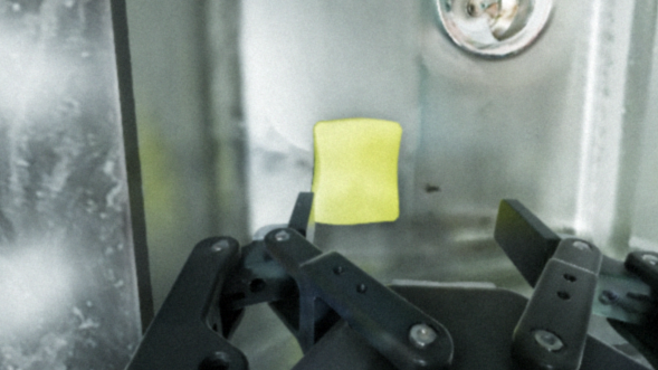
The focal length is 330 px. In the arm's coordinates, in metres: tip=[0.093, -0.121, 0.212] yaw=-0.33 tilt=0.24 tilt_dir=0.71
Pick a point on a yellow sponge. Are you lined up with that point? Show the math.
Yellow sponge: at (359, 197)
Going straight down, the gripper lands at: (360, 167)
Gap right in the image ~ -0.001 m
Gap up in the image ~ -0.026 m
Image right, in the arm's axes = (cos(yaw), sin(yaw)) = (cos(-0.33), sin(-0.33)) = (0.946, -0.324)
Image up, in the arm's axes = (-sin(yaw), cos(yaw)) = (0.324, 0.946)
Move = gap right * image right + gap up * image up = -0.001 * (0.946, -0.324) + (-0.026) * (0.324, 0.946) = (-0.009, -0.024) m
Goal = tip + move = (0.093, -0.121) + (-0.009, -0.024) = (0.084, -0.145) m
Length of the move = sqrt((-0.009)**2 + (-0.024)**2) = 0.026 m
Lined up (within 0.02 m)? 0.026 >= 0.02, so no
